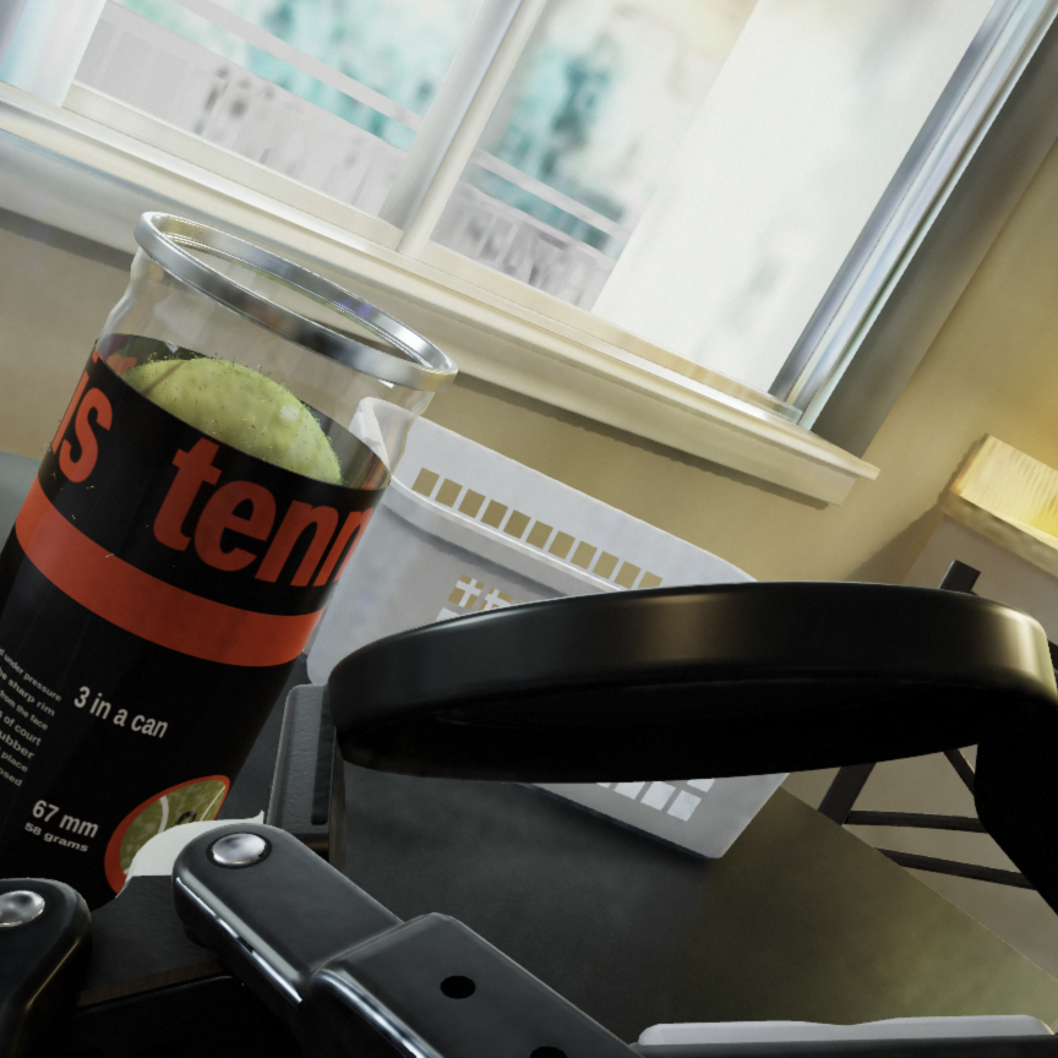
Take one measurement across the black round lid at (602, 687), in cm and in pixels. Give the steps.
True size ≈ 7.2 cm
Edge pixels: (329, 706), (1050, 658)
Size in the image = √((1050 − 329)² + (706 − 658)²) = 723 px
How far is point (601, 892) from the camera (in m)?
0.594
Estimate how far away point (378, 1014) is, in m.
0.086
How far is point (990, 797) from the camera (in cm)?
15.7
